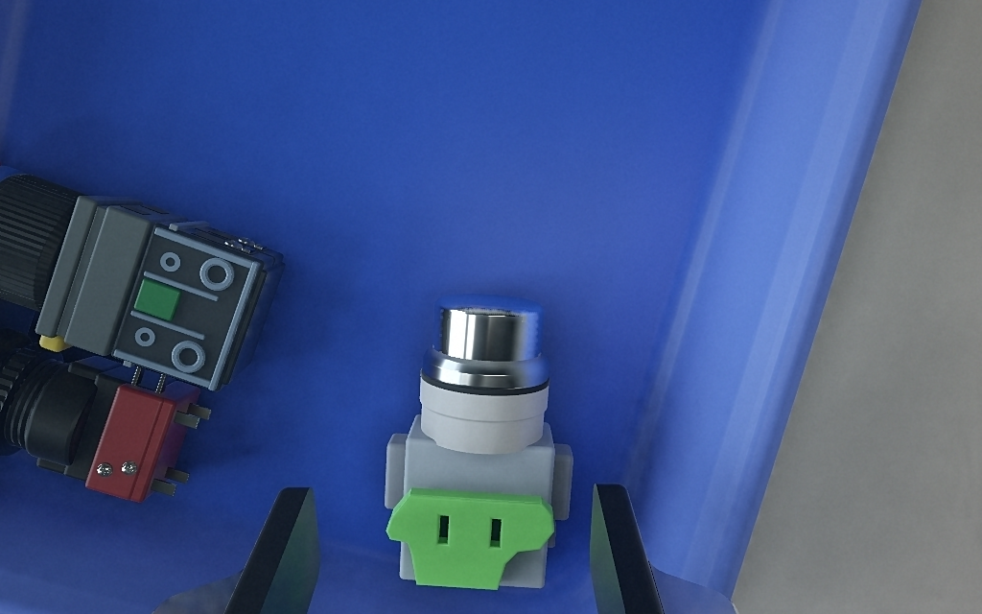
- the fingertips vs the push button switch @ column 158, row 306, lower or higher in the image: lower
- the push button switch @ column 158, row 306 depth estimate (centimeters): 16
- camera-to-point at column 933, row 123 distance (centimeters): 19
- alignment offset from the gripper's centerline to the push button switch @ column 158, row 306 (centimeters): 6 to the left / 4 up
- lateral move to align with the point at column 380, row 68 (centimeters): 2 to the left
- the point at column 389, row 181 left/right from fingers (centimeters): 2 to the left
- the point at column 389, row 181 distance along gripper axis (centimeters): 5
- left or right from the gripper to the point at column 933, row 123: right
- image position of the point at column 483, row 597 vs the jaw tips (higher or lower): lower
